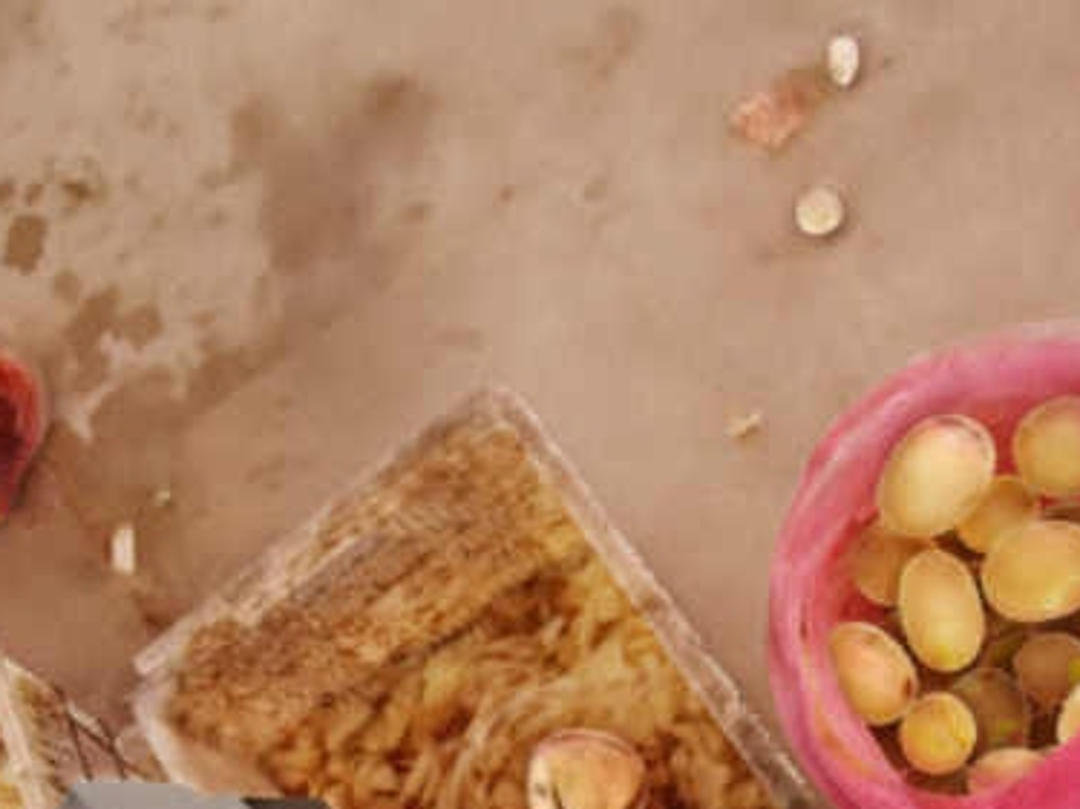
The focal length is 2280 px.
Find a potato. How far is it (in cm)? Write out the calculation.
Position in the image: (565, 770)
Opposite edges: (527, 787), (647, 787)
Size in the image = 647 - 527 = 120 px
True size: about 8.2 cm
Depth = focal length * true size / size in the image = 2280 * 8.2 / 120 = 155.8 cm
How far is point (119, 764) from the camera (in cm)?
177.3
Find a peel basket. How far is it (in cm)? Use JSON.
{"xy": [488, 447], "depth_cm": 157.3}
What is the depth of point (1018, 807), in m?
1.203
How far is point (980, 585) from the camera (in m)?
1.341
